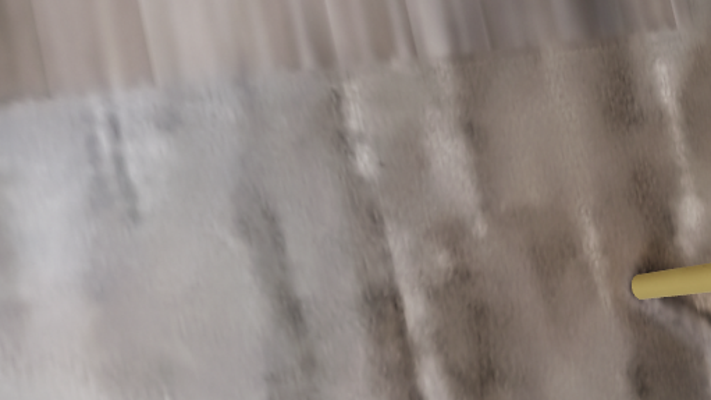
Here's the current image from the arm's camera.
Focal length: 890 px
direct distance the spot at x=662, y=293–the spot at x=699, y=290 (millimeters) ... 39
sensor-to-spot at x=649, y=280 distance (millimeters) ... 813
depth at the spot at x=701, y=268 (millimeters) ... 766
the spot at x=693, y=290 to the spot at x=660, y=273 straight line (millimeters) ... 39
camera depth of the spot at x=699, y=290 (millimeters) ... 771
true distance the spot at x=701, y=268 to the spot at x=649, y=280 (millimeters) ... 59
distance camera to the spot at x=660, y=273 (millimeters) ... 806
